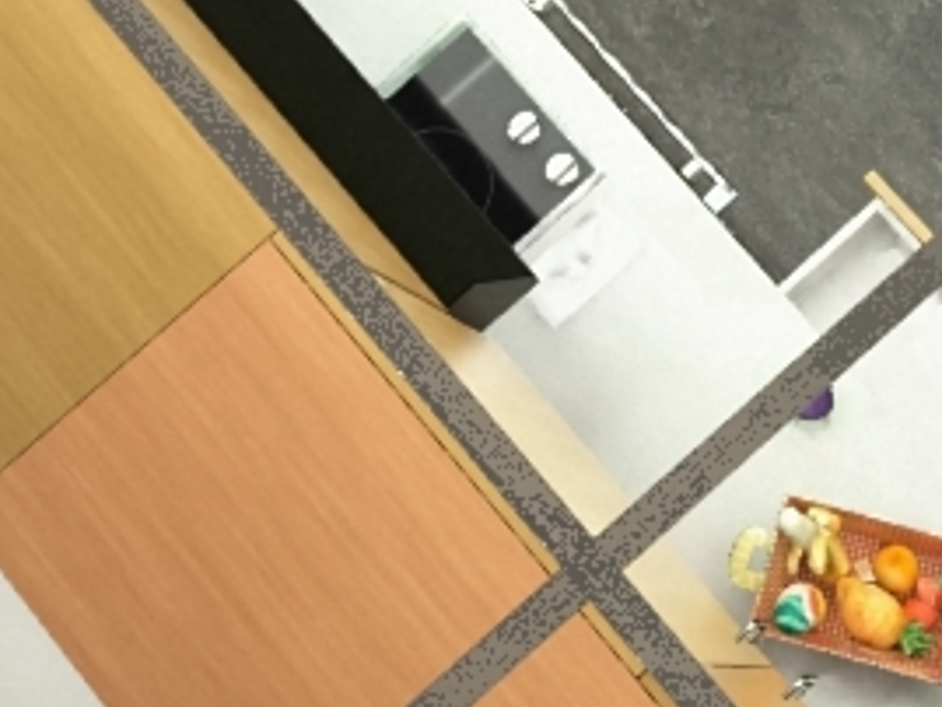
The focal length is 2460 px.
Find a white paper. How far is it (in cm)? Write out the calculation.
Location: (562, 264)
Opposite edges: (532, 311), (623, 220)
Apparent size = sqrt((623 - 532)**2 + (311 - 220)**2) = 129 px
Physical size ~ 17.3 cm
Distance from the camera = focal length * physical size / apparent size = 2460 * 17.3 / 129 = 329.9 cm
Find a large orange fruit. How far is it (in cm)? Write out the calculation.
Location: (870, 603)
Opposite edges: (837, 586), (919, 657)
Apparent size = sqrt((919 - 837)**2 + (657 - 586)**2) = 108 px
Physical size ~ 14.0 cm
Distance from the camera = focal length * physical size / apparent size = 2460 * 14.0 / 108 = 318.9 cm
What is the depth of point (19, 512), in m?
2.04
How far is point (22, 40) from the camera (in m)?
2.13
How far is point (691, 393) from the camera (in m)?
3.28
